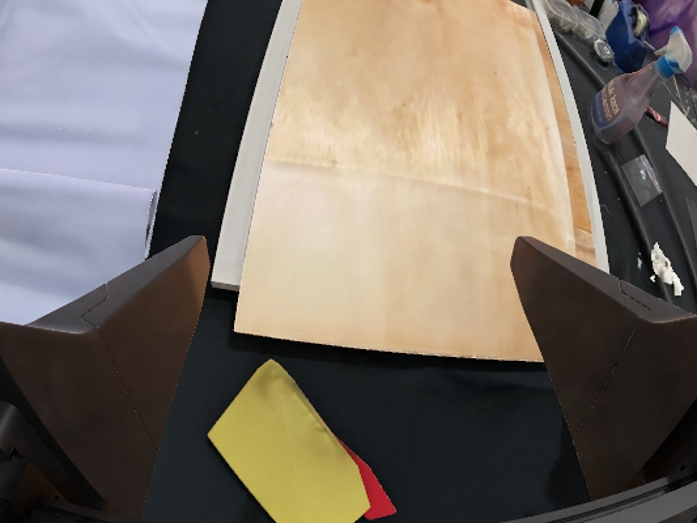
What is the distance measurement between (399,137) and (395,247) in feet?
0.395

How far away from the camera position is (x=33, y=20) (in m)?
0.307

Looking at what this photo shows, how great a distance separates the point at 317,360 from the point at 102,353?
28.9cm

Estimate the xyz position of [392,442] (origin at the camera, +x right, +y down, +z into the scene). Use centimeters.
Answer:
(3.8, 15.7, 33.6)

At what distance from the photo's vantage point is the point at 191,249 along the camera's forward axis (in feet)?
0.320

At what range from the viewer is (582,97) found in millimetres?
565

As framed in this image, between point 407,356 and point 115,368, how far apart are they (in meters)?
0.318

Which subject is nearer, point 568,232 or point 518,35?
point 568,232

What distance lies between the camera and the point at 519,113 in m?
0.472

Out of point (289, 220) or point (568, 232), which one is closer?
point (289, 220)

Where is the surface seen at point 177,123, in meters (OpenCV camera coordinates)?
(-0.171, -0.136, 0.374)

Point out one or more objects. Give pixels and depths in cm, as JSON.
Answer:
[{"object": "pale wooden board", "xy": [347, 196], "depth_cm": 37.0}]

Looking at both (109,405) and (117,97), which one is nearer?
(109,405)

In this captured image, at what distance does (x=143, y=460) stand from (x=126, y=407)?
1.5 centimetres

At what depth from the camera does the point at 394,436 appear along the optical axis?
0.338 meters

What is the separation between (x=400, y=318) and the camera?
0.347 m

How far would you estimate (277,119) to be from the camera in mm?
377

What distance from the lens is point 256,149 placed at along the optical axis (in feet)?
1.194
